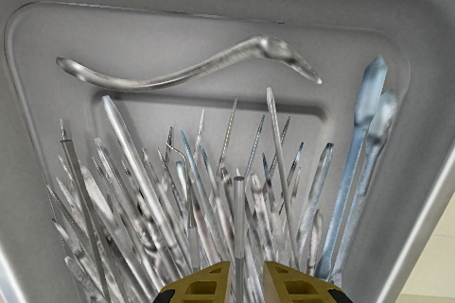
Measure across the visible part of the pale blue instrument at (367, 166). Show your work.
Actual size ≈ 11.5 cm
Opposite edges: (333, 282), (392, 87)
Size in pixels = √((392 - 333)² + (282 - 87)²) = 204 px
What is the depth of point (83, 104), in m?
0.11
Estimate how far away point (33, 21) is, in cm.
9.2
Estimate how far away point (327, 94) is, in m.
0.10
